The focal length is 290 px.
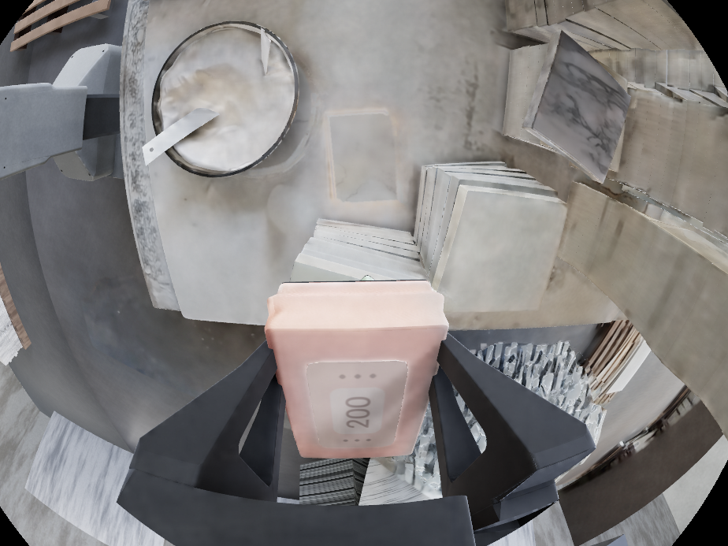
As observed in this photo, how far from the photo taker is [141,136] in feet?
0.819

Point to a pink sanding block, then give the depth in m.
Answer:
[357,383], 0.103 m

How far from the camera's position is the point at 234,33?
0.577 ft

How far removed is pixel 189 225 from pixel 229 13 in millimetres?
250

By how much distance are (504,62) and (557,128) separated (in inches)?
4.89

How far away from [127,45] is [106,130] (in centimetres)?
53.6

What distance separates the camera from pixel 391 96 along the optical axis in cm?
24.9

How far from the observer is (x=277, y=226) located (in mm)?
308

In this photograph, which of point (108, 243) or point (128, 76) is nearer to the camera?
point (128, 76)

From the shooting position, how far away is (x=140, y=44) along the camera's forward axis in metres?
0.192

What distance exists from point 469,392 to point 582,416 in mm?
1564

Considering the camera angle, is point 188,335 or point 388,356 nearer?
point 388,356

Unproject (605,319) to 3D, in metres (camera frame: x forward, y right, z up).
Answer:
(0.415, 0.465, -0.087)

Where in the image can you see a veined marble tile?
(578, 83)

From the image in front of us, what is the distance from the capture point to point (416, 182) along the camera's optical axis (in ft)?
0.962

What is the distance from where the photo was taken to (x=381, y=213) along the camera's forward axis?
1.011 feet

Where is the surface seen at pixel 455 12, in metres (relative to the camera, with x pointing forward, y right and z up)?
(0.203, 0.098, 0.269)

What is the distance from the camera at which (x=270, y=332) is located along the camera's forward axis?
0.089 meters

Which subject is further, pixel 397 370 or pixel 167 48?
pixel 167 48
